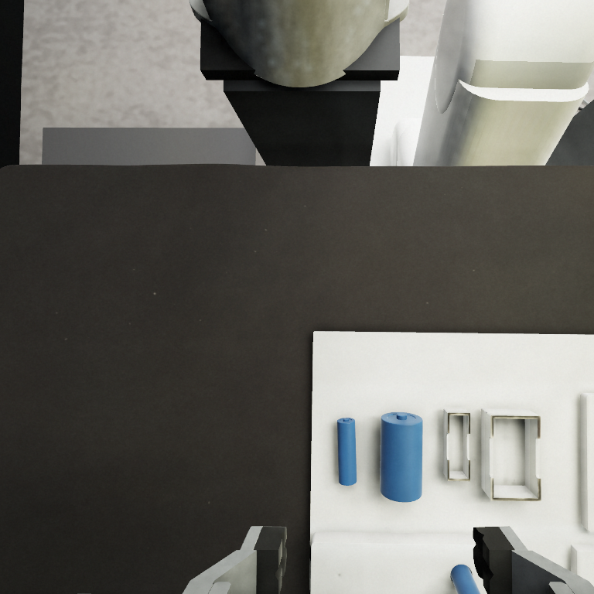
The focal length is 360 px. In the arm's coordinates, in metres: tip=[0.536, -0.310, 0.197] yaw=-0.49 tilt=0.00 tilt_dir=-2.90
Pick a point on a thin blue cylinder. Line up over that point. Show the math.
Thin blue cylinder: pixel (349, 468)
Spot straight below the gripper: (364, 425)
Offset right in the picture ≈ -0.013 m
Offset up in the picture ≈ -0.029 m
Picture right, in the arm's axes = (cos(yaw), sin(yaw)) = (cos(-0.49), sin(-0.49)) = (0.882, -0.471)
Picture up, in the arm's axes = (-sin(yaw), cos(yaw)) = (0.471, 0.882)
Move = offset right · picture right + offset up · picture up = -0.013 · (0.882, -0.471) + (-0.029) · (0.471, 0.882) = (-0.025, -0.019) m
Target = tip + move = (0.536, -0.310) + (-0.025, -0.019) = (0.511, -0.329) m
Length of the move = √((-0.025)² + (-0.019)²) = 0.031 m
Lined up before moving (within 0.02 m)? 0.031 ≥ 0.02, so no
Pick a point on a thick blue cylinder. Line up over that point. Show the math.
Thick blue cylinder: pixel (394, 430)
Spot straight below the gripper: (364, 425)
Offset right in the picture ≈ 0.021 m
Offset up in the picture ≈ 0.005 m
Picture right, in the arm's axes = (cos(yaw), sin(yaw)) = (cos(-0.49), sin(-0.49)) = (0.882, -0.471)
Picture up, in the arm's axes = (-sin(yaw), cos(yaw)) = (0.471, 0.882)
Move = offset right · picture right + offset up · picture up = 0.021 · (0.882, -0.471) + 0.005 · (0.471, 0.882) = (0.021, -0.005) m
Target = tip + move = (0.536, -0.310) + (0.021, -0.005) = (0.557, -0.315) m
Length of the move = √(0.021² + (-0.005)²) = 0.022 m
Lined up before moving (within 0.02 m)? 0.022 ≥ 0.02, so no
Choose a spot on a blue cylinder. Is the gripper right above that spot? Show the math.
Blue cylinder: pixel (464, 579)
Spot straight below the gripper: (364, 425)
Offset right in the picture ≈ 0.073 m
Offset up in the picture ≈ -0.106 m
Picture right, in the arm's axes = (cos(yaw), sin(yaw)) = (cos(-0.49), sin(-0.49)) = (0.882, -0.471)
Picture up, in the arm's axes = (-sin(yaw), cos(yaw)) = (0.471, 0.882)
Move = offset right · picture right + offset up · picture up = 0.073 · (0.882, -0.471) + (-0.106) · (0.471, 0.882) = (0.014, -0.128) m
Target = tip + move = (0.536, -0.310) + (0.014, -0.128) = (0.550, -0.438) m
Length of the move = √(0.014² + (-0.128)²) = 0.129 m
Lined up (within 0.02 m)? 0.129 ≥ 0.02, so no
